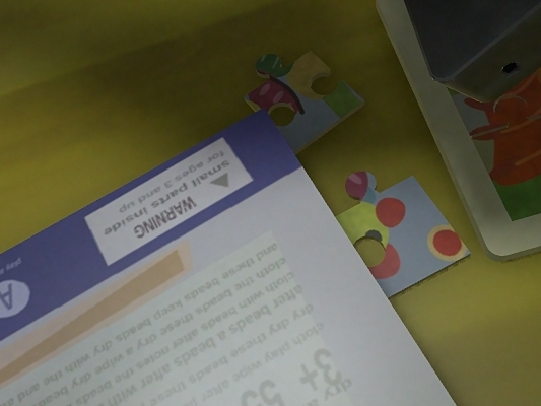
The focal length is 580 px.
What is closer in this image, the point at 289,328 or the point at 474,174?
the point at 289,328

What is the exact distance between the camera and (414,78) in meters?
0.190

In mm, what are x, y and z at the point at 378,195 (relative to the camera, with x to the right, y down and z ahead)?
(33, -2, 177)

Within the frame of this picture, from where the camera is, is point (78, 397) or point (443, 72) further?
point (78, 397)

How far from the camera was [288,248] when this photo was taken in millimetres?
147

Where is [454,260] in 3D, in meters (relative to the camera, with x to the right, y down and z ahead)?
(0.052, 0.016, 0.164)

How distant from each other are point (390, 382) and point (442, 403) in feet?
0.038

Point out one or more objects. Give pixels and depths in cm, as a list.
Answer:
- white framed puzzle board (471, 171): 17.2 cm

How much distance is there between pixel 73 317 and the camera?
0.150 m

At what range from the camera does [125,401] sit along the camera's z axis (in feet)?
0.451

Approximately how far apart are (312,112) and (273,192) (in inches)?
1.95

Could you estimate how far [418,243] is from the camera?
0.550ft

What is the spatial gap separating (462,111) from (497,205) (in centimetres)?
3.4

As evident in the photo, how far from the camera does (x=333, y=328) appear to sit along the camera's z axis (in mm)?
136

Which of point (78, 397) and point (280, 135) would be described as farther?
point (280, 135)

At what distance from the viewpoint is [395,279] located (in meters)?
0.164

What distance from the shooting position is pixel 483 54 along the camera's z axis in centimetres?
9.6

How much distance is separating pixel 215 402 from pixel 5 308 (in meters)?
0.064
